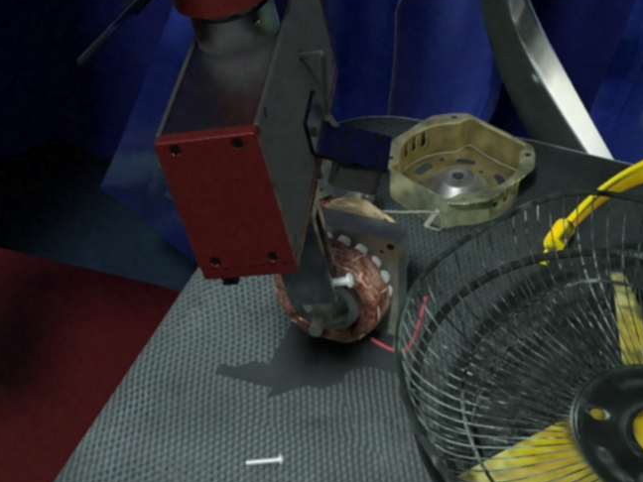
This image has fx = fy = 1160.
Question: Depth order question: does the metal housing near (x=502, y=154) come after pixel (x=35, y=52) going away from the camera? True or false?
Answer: false

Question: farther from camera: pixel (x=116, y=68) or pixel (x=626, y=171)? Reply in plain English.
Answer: The more distant is pixel (x=116, y=68).

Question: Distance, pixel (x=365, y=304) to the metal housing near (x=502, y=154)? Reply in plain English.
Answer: Somewhere around 8.8 inches.

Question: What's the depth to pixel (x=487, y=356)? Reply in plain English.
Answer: Looks like 28.4 inches.

